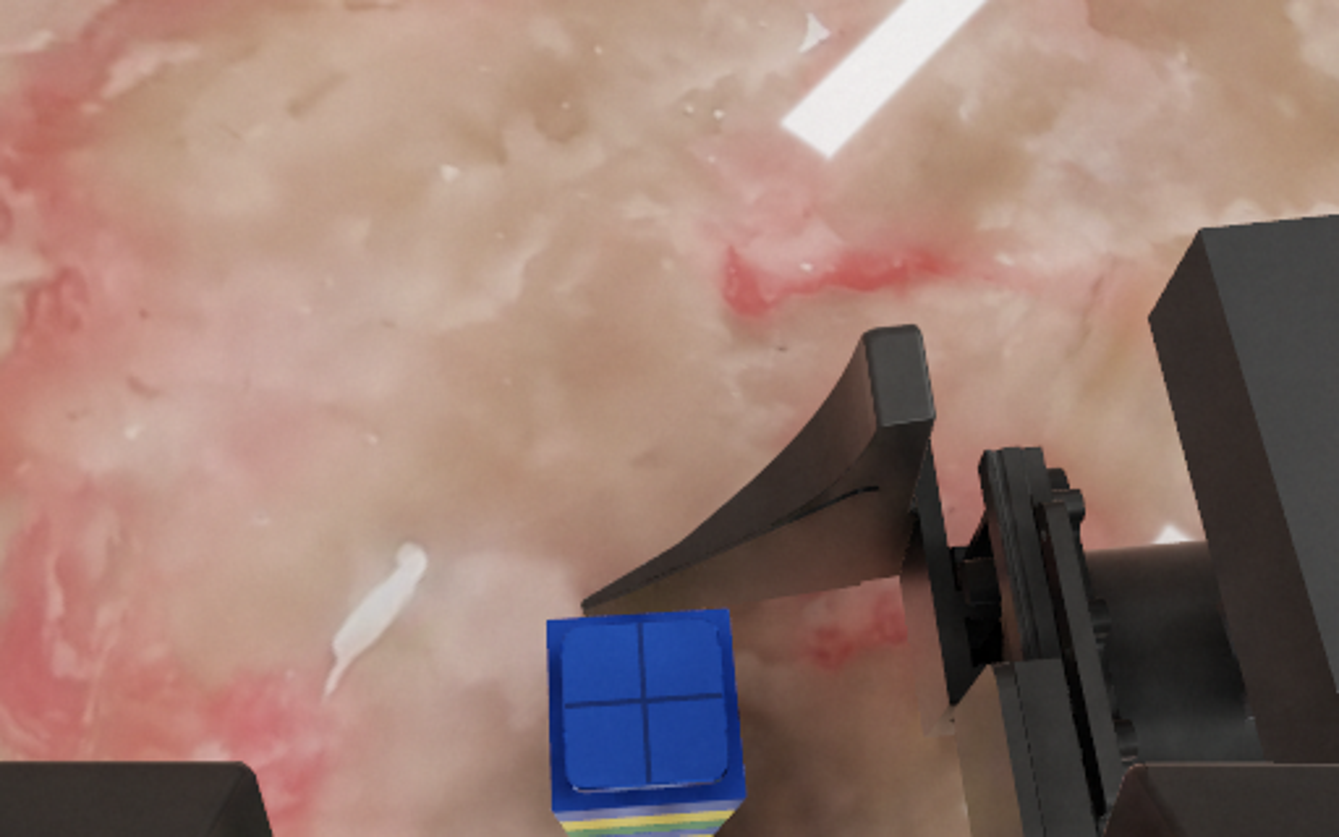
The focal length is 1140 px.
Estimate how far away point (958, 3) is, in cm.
40.9
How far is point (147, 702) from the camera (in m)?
0.302
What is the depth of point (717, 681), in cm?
18.9
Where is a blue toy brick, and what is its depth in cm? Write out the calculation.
Position in the image: (608, 741)
Edge pixels: (637, 615), (649, 815)
Size in the image = √((649 - 637)² + (815 - 615)²) = 200 px
True size ≈ 3.3 cm
Distance from the camera = focal length × true size / size in the image = 1140 × 3.3 / 200 = 18.8 cm
